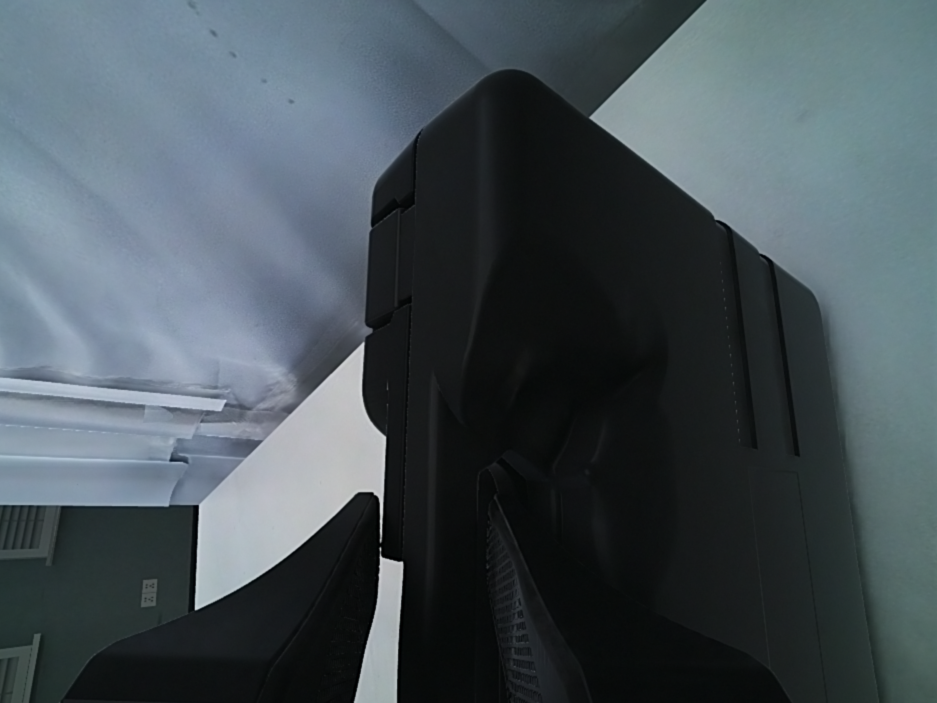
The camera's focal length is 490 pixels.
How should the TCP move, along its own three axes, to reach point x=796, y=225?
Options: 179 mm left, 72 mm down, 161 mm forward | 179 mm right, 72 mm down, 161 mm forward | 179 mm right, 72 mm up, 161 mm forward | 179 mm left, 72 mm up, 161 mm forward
179 mm right, 72 mm up, 161 mm forward
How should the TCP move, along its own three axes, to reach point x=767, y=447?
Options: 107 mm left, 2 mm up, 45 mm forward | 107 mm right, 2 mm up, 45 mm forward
107 mm right, 2 mm up, 45 mm forward
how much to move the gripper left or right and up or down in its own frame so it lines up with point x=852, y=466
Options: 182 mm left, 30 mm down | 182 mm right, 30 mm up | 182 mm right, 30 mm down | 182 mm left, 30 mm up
182 mm right, 30 mm down
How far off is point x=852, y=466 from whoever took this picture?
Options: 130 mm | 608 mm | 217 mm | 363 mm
217 mm
